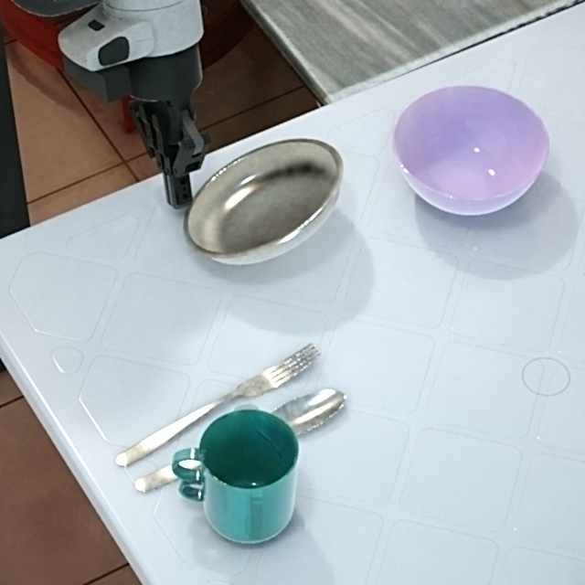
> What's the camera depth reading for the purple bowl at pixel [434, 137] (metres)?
2.30
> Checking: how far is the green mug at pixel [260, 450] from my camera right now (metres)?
2.04
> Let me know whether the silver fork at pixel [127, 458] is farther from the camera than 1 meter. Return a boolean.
True
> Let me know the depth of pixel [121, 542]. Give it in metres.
2.04
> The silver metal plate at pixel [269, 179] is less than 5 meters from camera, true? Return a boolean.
True
